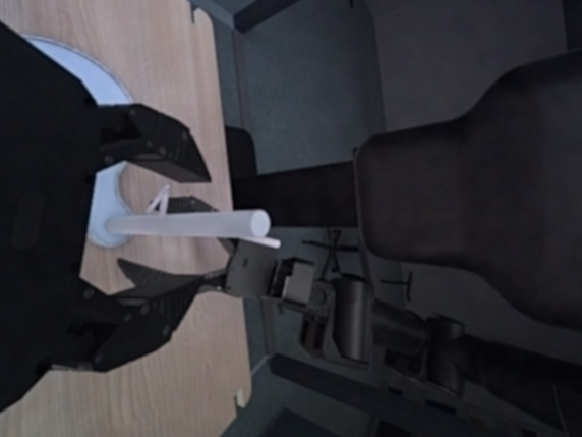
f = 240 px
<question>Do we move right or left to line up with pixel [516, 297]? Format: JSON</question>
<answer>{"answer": "right"}</answer>
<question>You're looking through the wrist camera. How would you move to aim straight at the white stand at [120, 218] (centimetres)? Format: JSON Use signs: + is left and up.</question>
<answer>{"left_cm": 13.2, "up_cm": 1.2}</answer>
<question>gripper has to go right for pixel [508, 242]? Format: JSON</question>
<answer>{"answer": true}</answer>
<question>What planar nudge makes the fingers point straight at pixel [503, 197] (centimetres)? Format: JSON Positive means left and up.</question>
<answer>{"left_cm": -28.0, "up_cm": 2.9}</answer>
